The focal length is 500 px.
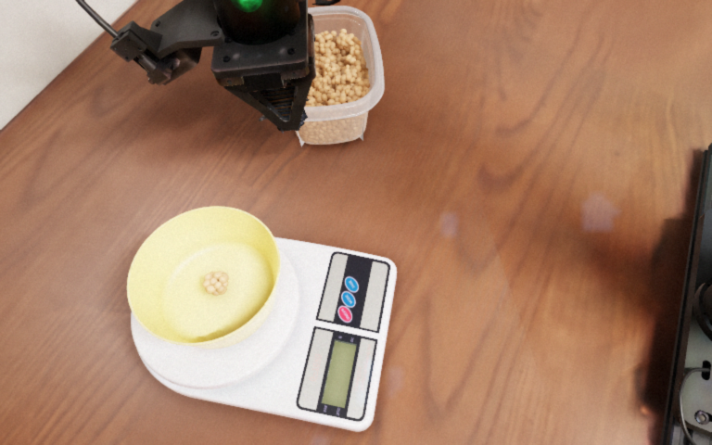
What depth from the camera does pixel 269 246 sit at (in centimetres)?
41.5

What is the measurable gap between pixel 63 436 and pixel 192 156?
0.30 metres

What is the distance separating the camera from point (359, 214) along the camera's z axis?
1.678ft

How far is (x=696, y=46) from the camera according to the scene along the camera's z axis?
0.62 m

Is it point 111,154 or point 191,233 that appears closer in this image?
point 191,233

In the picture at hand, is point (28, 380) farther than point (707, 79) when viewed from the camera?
No

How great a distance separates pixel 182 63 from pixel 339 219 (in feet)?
0.69

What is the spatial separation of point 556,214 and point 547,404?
7.38 inches

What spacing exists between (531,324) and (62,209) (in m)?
0.49

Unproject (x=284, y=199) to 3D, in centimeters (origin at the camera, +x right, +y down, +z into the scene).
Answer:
(-7.5, -2.4, 52.5)

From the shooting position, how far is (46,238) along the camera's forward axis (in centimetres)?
51.2

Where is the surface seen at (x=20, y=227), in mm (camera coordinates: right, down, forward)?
(-348, 5, 520)

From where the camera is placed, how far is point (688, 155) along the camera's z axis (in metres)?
0.53

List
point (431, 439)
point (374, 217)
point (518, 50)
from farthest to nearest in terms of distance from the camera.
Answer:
point (518, 50)
point (374, 217)
point (431, 439)

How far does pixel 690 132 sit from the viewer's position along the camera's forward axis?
549 mm

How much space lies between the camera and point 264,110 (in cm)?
41.0

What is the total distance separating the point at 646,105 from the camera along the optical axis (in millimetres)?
571
